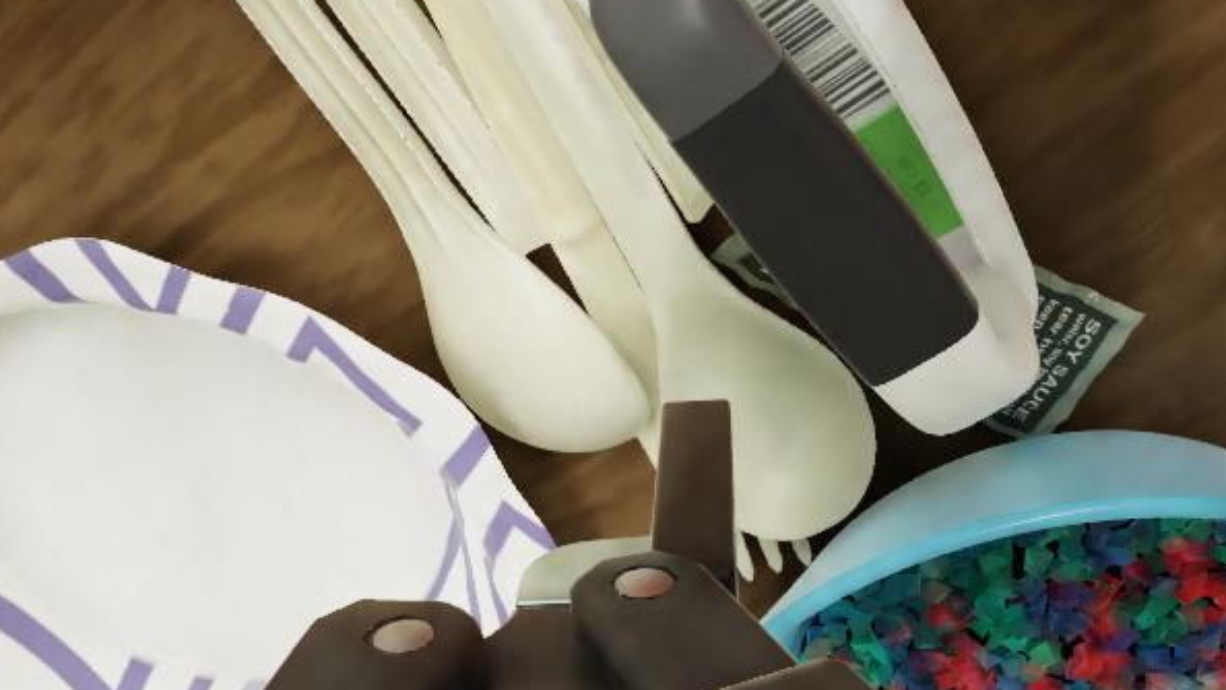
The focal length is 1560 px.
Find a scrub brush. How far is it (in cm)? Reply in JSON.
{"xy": [783, 91], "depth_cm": 19.5}
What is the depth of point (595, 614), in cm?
12.0
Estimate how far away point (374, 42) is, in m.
0.26
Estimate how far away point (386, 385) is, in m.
0.27
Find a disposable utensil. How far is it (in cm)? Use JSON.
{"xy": [403, 60], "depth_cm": 26.1}
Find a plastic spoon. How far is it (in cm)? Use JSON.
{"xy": [500, 331], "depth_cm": 27.8}
